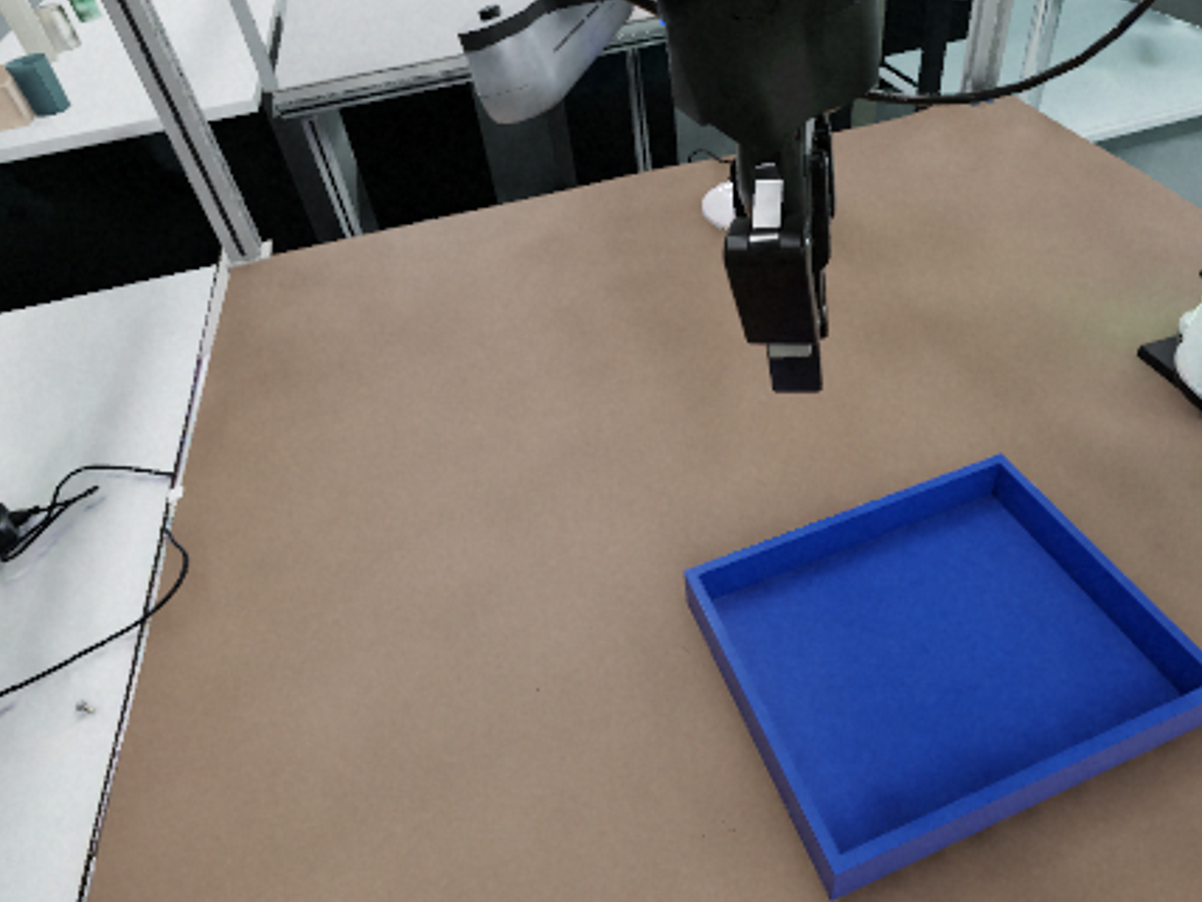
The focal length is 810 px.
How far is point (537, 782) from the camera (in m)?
0.551
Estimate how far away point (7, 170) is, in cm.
165.9
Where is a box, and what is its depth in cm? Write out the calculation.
Location: (970, 720)
Endpoints: (890, 495), (1037, 803)
Size in pixels = sqrt((1037 - 890)^2 + (803 - 495)^2) = 341 px
Real size: about 22.7 cm
Depth = focal length * real size / size in pixels = 810 * 22.7 / 341 = 53.9 cm
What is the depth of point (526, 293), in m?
1.000
